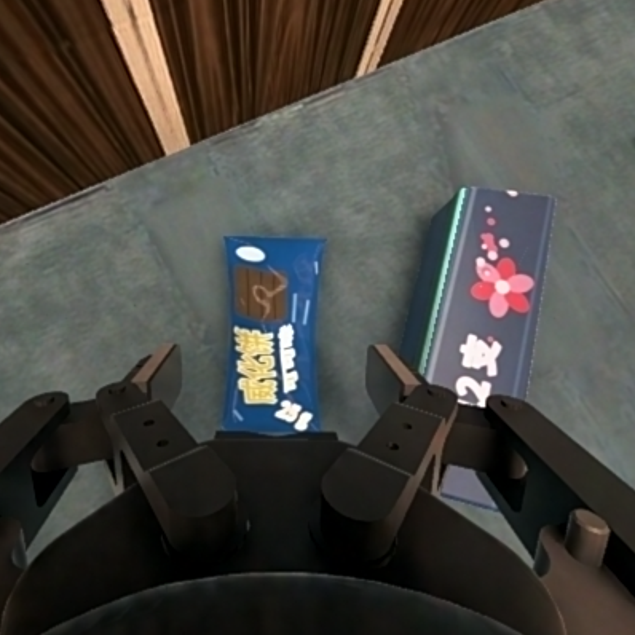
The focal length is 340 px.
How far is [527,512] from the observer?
0.309 feet

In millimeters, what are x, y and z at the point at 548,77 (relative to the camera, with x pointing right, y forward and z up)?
(156, 262, 178)

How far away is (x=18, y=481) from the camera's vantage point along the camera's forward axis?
0.069m

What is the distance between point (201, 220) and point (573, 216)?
0.243m

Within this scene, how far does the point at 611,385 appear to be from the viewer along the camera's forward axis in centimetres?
23.8

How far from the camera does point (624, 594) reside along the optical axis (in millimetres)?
70

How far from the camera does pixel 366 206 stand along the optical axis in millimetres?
228

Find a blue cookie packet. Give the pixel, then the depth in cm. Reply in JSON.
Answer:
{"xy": [259, 334], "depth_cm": 17.2}

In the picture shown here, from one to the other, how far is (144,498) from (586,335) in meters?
0.259

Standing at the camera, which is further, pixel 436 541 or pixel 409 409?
pixel 409 409

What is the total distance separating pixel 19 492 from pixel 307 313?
0.456ft

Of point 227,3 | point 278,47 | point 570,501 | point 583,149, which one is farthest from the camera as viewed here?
point 278,47

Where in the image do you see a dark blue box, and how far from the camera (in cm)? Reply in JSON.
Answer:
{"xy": [429, 249], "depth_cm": 21.8}

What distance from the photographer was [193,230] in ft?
0.680

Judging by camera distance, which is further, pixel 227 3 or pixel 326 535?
pixel 227 3

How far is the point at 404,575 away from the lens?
5.9cm

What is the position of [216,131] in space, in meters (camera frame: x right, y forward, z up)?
(-0.254, 0.719, 0.443)

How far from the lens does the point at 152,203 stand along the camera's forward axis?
20.5 cm

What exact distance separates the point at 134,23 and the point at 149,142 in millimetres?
274
